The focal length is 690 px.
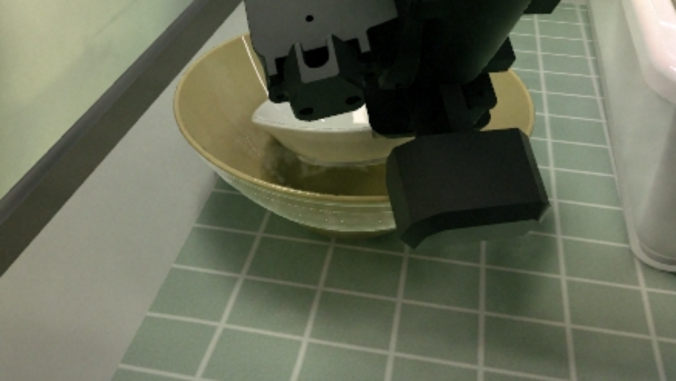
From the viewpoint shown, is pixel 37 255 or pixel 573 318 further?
pixel 37 255

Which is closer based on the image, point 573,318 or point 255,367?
point 255,367

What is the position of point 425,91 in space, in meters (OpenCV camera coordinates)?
(0.038, -0.043, 0.303)

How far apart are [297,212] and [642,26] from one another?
20.8cm

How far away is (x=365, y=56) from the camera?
10.25 inches

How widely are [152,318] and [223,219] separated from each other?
0.09 m

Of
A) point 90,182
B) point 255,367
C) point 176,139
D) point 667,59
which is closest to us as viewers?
point 667,59

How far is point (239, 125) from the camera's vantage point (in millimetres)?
474

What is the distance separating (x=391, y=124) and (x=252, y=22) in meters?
0.08

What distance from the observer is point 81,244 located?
438mm

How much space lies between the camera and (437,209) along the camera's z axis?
0.877 feet

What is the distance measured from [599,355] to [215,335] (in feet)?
0.69

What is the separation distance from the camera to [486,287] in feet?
1.37

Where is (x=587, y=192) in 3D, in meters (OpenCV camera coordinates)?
(0.177, 0.001, 0.495)

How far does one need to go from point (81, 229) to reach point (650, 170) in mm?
359

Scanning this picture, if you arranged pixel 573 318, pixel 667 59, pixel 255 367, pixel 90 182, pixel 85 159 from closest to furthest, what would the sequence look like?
pixel 667 59 → pixel 255 367 → pixel 573 318 → pixel 90 182 → pixel 85 159

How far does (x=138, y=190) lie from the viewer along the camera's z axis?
1.588ft

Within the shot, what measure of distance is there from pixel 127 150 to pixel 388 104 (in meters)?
0.27

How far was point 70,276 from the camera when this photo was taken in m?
0.41

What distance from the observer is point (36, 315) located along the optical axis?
390mm

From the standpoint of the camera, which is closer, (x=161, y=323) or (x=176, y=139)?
(x=161, y=323)

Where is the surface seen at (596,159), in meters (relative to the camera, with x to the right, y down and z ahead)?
(0.196, -0.023, 0.528)

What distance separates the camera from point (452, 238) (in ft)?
0.93
